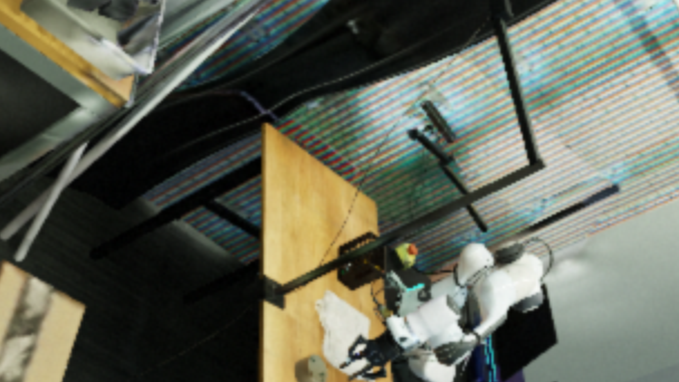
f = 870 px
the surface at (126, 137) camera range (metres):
3.1
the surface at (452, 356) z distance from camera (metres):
2.4
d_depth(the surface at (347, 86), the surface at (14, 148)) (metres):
0.5
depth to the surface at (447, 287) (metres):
3.1
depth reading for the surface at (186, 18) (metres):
2.9
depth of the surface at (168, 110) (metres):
3.0
